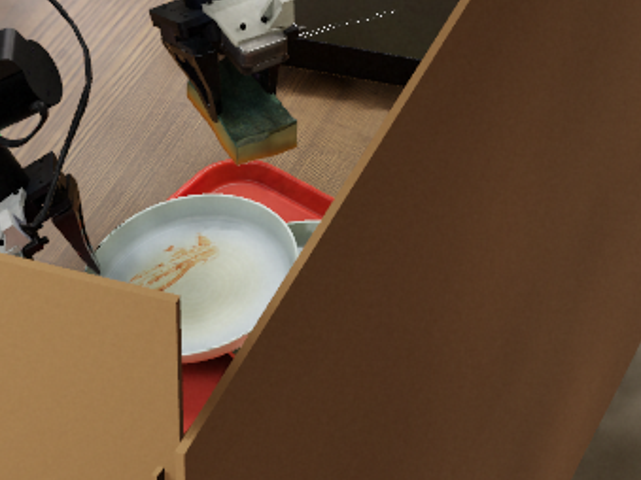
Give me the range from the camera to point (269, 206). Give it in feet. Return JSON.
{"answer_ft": 9.0}

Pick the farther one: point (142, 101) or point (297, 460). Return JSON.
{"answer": "point (142, 101)"}

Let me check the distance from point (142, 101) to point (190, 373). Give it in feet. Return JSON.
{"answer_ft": 1.1}

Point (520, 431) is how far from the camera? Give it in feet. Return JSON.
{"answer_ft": 7.6}

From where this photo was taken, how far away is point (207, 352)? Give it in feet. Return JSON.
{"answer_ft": 8.4}

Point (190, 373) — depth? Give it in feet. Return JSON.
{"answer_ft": 8.6}

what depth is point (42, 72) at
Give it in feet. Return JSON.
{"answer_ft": 8.2}

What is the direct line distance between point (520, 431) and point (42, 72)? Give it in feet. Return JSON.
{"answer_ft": 1.6}

